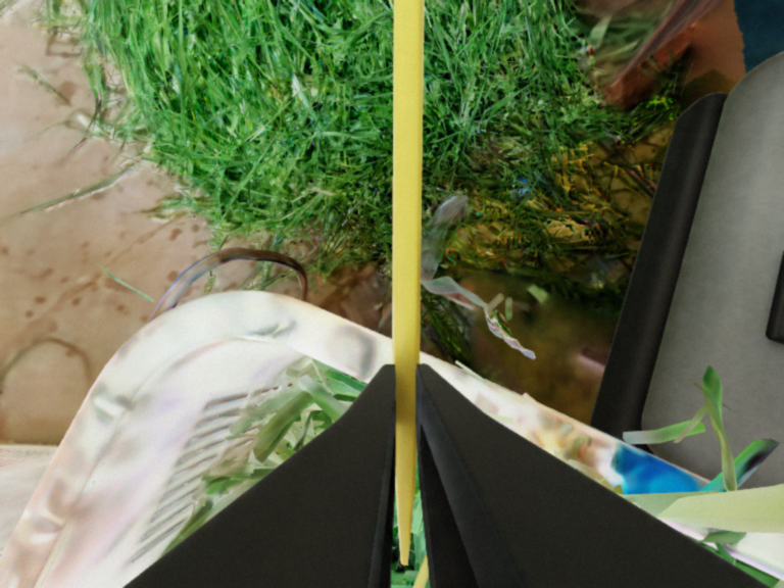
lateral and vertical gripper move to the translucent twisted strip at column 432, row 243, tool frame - Right by 2.2 inches / down by 2.3 inches
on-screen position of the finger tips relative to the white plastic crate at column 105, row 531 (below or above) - Above
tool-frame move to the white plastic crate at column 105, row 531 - Left by 5.3 inches / down by 4.0 inches / forward by 1.0 inches
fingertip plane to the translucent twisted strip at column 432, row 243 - 15.9 inches
